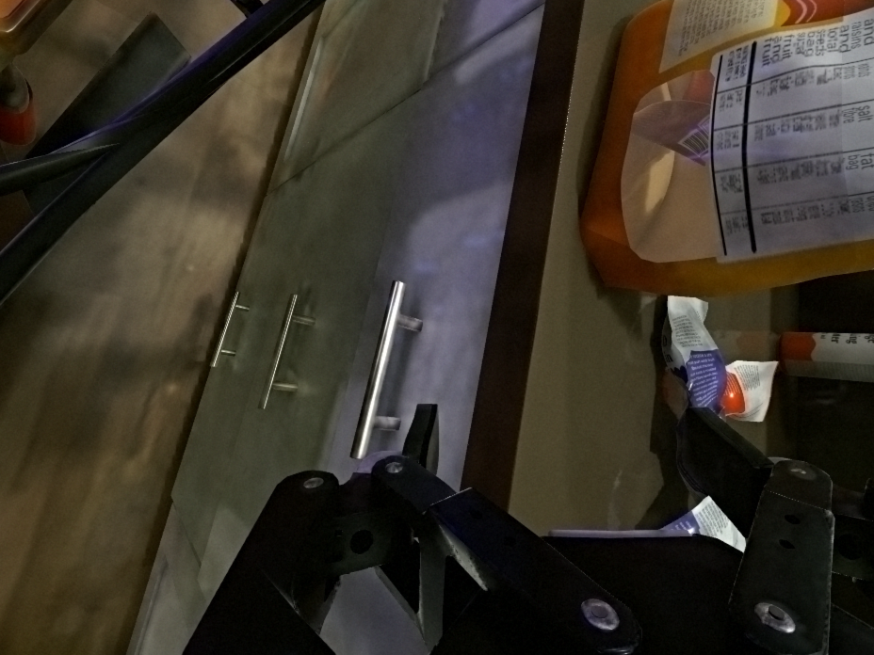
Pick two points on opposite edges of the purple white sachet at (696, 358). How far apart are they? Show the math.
True size ≈ 4.2 cm
Endpoints: (667, 366), (720, 352)
Size in the image = √((720 - 667)² + (366 - 352)²) = 55 px
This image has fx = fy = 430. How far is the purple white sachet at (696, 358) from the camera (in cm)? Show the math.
Depth = focal length × true size / size in the image = 430 × 4.2 / 55 = 32.8 cm
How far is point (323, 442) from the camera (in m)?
0.41
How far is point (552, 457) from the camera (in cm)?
24.6
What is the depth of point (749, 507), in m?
0.11
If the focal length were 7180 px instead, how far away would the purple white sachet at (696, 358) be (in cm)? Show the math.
Depth = focal length × true size / size in the image = 7180 × 4.2 / 55 = 548.3 cm
